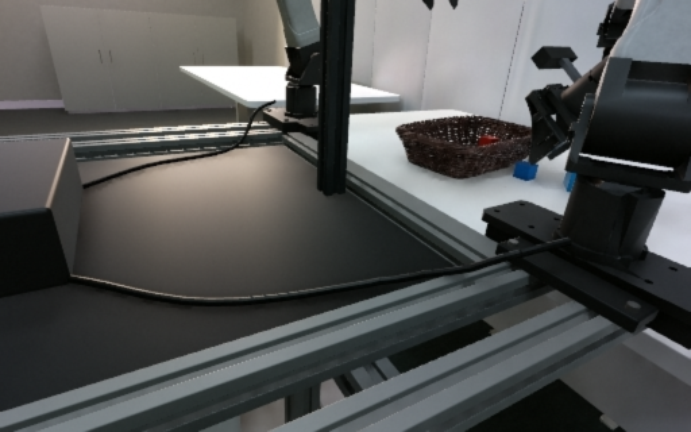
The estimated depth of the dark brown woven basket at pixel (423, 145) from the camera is seventy-four centimetres.
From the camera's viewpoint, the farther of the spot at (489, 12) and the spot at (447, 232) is the spot at (489, 12).
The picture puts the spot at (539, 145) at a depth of sixty-eight centimetres.
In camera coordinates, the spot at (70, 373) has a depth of twenty-four centimetres.
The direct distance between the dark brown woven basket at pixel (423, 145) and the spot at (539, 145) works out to twenty centimetres.
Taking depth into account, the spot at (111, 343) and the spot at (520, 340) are twenty-eight centimetres apart.
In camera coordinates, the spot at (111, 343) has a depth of twenty-seven centimetres.
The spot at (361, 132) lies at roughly one hundred four centimetres from the camera.
